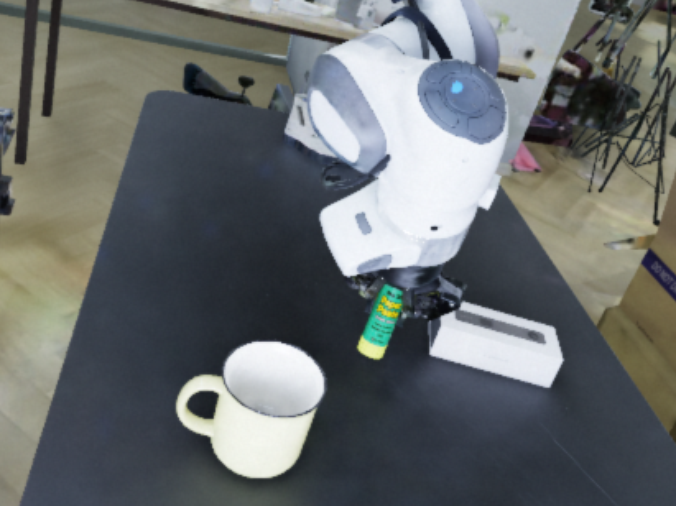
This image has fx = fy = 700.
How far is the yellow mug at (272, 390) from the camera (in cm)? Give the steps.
True span ≈ 11.8 cm
Opposite edges: (214, 449), (309, 354)
Span in pixels = √((309 − 214)² + (449 − 354)²) = 134 px
Depth = focal length × true span / span in pixels = 700 × 11.8 / 134 = 61.6 cm
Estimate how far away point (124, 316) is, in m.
0.77
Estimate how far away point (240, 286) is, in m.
0.87
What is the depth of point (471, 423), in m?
0.76
